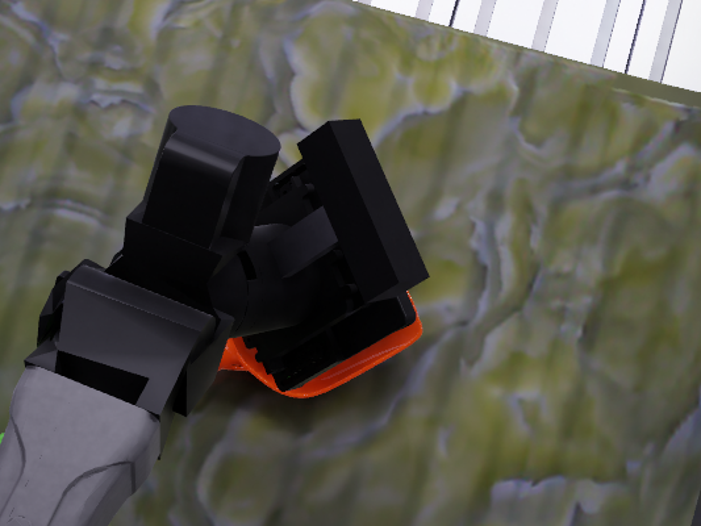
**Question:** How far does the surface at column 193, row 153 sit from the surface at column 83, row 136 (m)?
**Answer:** 0.320 meters

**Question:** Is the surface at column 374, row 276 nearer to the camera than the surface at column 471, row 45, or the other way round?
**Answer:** the surface at column 374, row 276

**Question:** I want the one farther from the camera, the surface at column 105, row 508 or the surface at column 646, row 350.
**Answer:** the surface at column 646, row 350

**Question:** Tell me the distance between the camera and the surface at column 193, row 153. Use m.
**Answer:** 0.743 meters

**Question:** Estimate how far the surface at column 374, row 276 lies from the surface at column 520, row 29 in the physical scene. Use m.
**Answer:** 0.329 meters

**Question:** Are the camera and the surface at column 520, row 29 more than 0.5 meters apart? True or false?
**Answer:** true

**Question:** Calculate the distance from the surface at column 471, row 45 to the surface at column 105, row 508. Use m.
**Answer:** 0.473 meters

